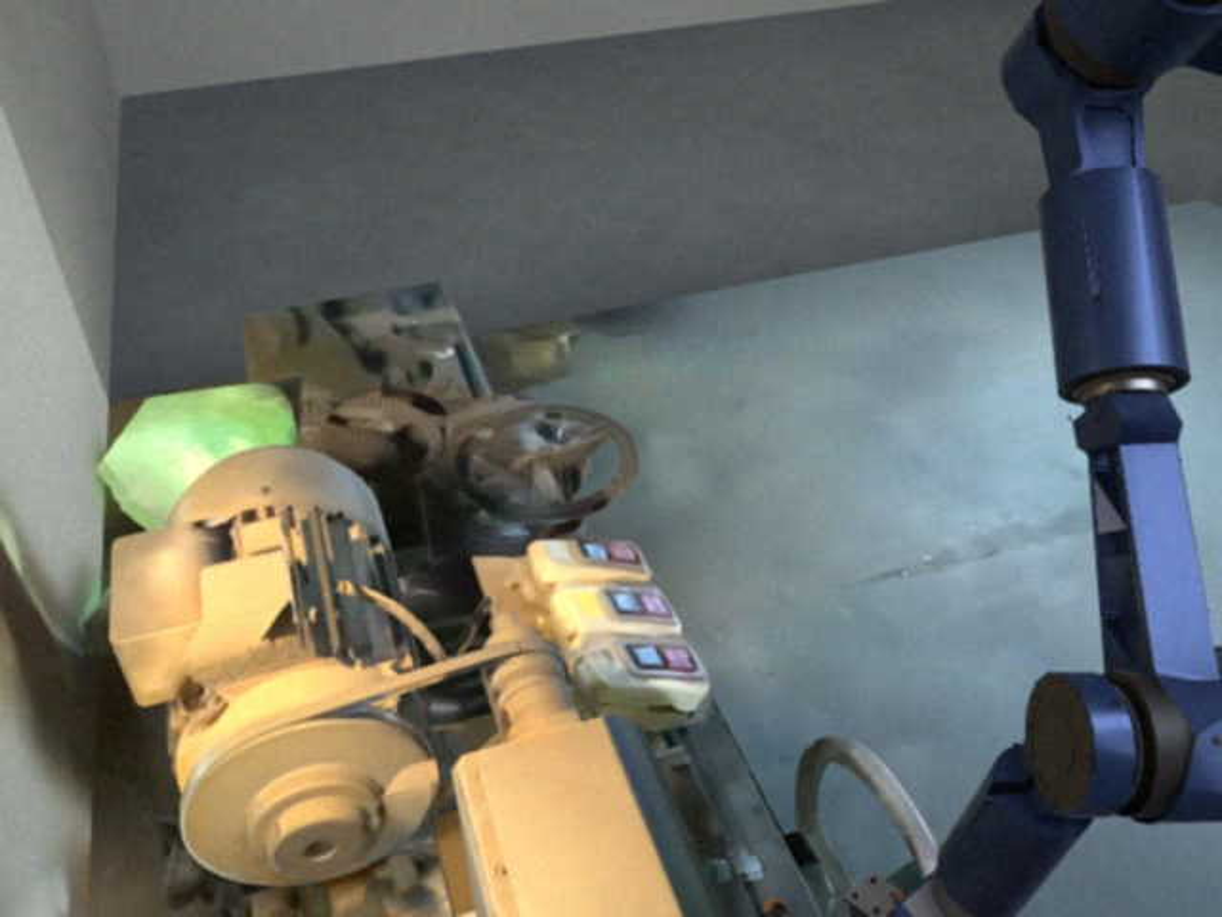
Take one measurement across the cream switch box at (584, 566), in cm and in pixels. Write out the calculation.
Physical size ≈ 9.5 cm
Edge pixels: (531, 578), (641, 555)
Apparent size = √((641 − 531)² + (578 − 555)²) = 112 px
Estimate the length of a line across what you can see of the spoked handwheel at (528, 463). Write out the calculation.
Physical size ≈ 24.5 cm
Edge pixels: (452, 463), (637, 463)
Apparent size = 637 − 452 = 185 px
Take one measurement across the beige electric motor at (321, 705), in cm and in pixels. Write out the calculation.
Physical size ≈ 29.5 cm
Edge pixels: (123, 537), (441, 807)
Apparent size = √((441 − 123)² + (807 − 537)²) = 417 px
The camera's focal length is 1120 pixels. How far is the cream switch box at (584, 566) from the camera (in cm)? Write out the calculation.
Depth = focal length × physical size / apparent size = 1120 × 9.5 / 112 = 95.0 cm
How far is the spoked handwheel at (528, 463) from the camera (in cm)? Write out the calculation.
Depth = focal length × physical size / apparent size = 1120 × 24.5 / 185 = 148.3 cm
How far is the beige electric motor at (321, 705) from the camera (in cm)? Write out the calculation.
Depth = focal length × physical size / apparent size = 1120 × 29.5 / 417 = 79.2 cm
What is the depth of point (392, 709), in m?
0.79
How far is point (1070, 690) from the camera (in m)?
0.49
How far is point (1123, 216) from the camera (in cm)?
54.2
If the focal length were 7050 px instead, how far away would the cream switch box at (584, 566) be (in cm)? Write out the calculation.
Depth = focal length × physical size / apparent size = 7050 × 9.5 / 112 = 598.0 cm
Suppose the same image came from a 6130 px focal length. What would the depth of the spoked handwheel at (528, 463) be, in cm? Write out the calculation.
Depth = focal length × physical size / apparent size = 6130 × 24.5 / 185 = 811.8 cm
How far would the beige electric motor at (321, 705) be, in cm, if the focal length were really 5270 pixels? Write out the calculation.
Depth = focal length × physical size / apparent size = 5270 × 29.5 / 417 = 372.8 cm
